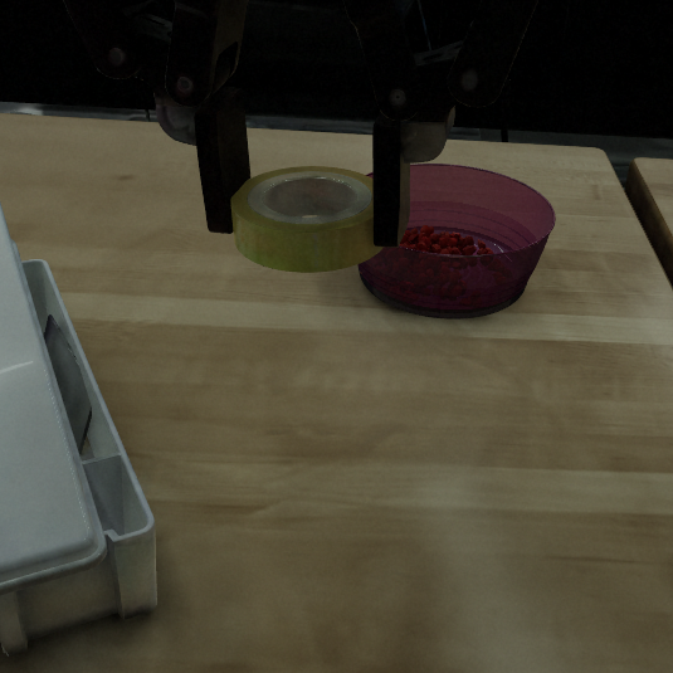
Please report the distance between the lens and the point at x=247, y=400. In cm, please. Roughly is fine. Say it as you would aloud.
Answer: Forty-five centimetres.
Calculate the distance from the point at x=247, y=400 to the point at x=481, y=613. In cm, please. Roughly is fine. Say it as you would aloud.
Answer: Sixteen centimetres.
Need to know how much deeper the point at x=147, y=482 is than the point at x=481, y=613. In cm, please. Roughly is fine. Say it as you would aloud.
Answer: Six centimetres.
Distance between the point at x=149, y=235 and the point at x=237, y=136 please
In cm, please. Roughly is fine. Say it as you would aloud.
Answer: Thirty-two centimetres.
How far do you reckon the point at x=74, y=488 is from the point at x=147, y=482 (cm)? Roughly is fine. Say it as you would aloud.
Answer: Nine centimetres.
The point at x=149, y=235 — depth (cm)? Roughly is fine. Say it as you would aloud.
Answer: Fifty-eight centimetres.
Estimate the distance from the camera to the point at x=237, y=136. In cm, please. Roughly is fine. Say it as you would aloud.
Answer: Twenty-seven centimetres.
How far does the camera sit from the point at x=74, y=488 (cm)? Roughly is fine. Say it as you would aloud.
Answer: Thirty-one centimetres.
